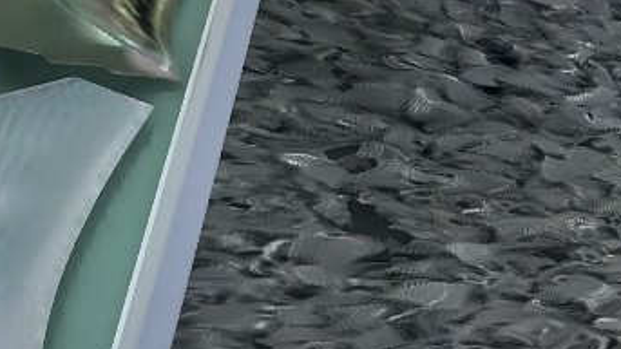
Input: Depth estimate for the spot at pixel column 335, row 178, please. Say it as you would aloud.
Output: Nine hundred twenty-one millimetres.
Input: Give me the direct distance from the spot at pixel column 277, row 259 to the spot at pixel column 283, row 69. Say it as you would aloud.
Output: Two hundred seven millimetres.
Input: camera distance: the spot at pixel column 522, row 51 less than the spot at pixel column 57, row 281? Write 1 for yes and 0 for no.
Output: 0
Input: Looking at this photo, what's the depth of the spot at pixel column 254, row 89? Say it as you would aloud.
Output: One thousand fifteen millimetres.
